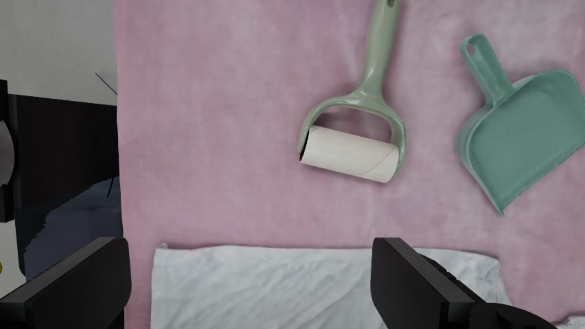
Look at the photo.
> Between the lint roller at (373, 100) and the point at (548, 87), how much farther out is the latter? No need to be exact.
5 centimeters.
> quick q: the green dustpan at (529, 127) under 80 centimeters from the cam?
Yes.
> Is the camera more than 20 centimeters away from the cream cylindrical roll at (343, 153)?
Yes.
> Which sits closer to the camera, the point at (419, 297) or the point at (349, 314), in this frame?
The point at (419, 297).
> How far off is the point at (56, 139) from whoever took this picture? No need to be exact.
40 centimeters.
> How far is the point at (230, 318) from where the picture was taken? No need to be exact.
38 centimeters.
